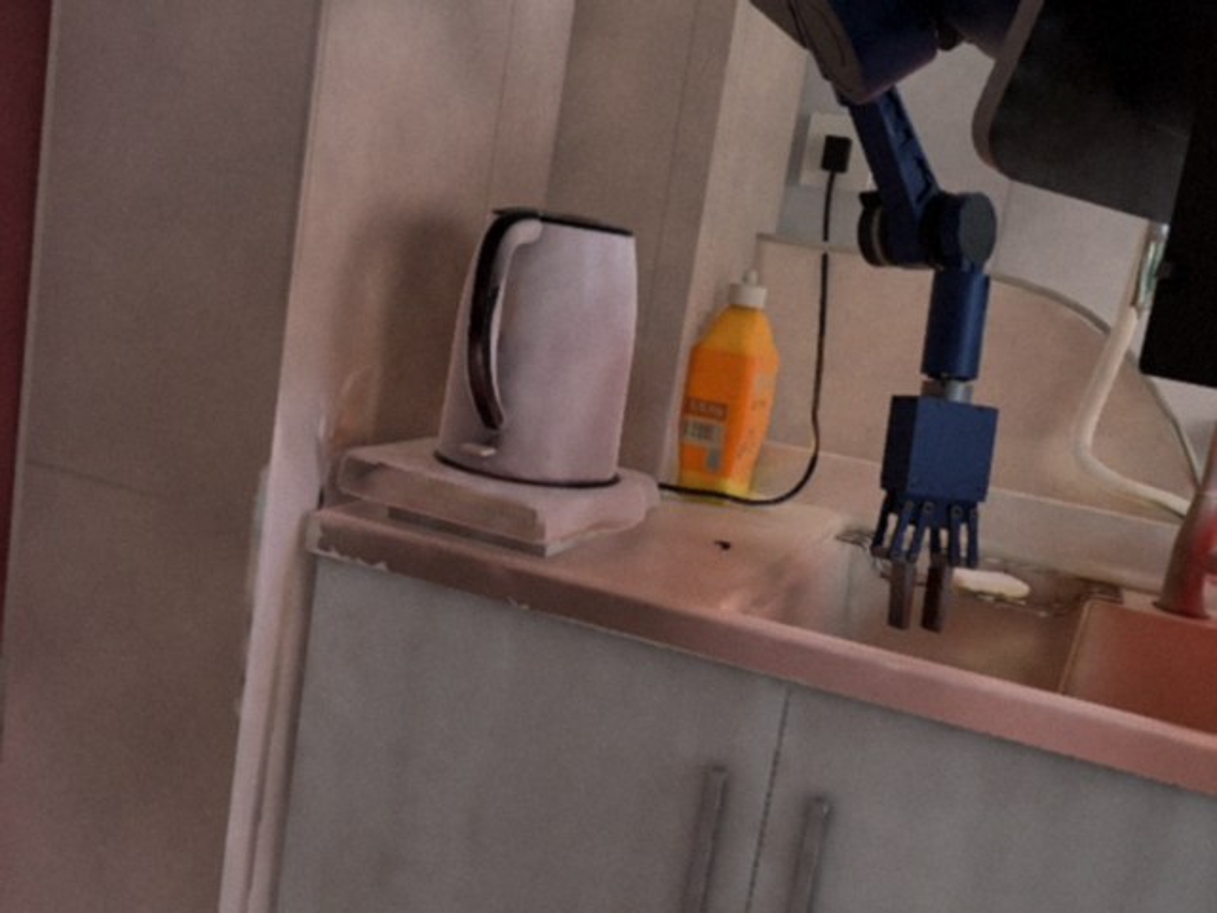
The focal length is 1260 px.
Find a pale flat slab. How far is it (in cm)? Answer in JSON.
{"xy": [438, 506], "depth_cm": 103.4}
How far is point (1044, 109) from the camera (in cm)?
51.0
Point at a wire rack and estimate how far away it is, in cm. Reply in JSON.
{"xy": [1054, 613], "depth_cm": 130.6}
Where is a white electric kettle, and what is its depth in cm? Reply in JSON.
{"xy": [531, 310], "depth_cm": 103.7}
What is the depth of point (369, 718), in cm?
107.2
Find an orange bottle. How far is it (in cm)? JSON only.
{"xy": [710, 400], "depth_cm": 135.5}
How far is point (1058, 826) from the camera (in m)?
0.872
